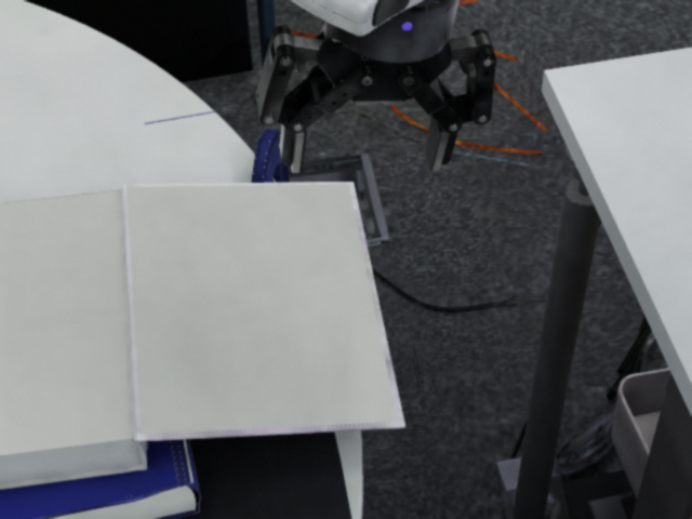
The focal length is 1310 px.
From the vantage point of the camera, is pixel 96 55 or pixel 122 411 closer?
pixel 122 411

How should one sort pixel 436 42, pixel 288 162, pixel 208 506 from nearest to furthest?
pixel 436 42, pixel 288 162, pixel 208 506

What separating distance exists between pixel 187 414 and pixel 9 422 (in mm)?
119

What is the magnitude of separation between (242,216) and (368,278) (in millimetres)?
109

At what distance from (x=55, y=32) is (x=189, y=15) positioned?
963 mm

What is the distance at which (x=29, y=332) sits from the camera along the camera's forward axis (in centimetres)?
92.0

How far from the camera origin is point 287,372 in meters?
0.910

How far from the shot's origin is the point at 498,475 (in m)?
1.662

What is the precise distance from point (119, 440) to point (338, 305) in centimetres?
19.3

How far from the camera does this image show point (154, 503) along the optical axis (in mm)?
888

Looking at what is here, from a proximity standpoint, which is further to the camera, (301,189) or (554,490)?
(554,490)

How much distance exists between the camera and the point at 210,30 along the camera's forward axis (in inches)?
87.73

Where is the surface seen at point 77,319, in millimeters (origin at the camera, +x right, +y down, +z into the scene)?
(-191, 43, 927)

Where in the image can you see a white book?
(151, 266)

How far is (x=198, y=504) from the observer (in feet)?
2.944

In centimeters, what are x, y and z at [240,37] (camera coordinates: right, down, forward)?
(-18.2, -38.4, 225.5)

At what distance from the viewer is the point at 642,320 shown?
6.371 feet

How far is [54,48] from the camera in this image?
1.237 meters
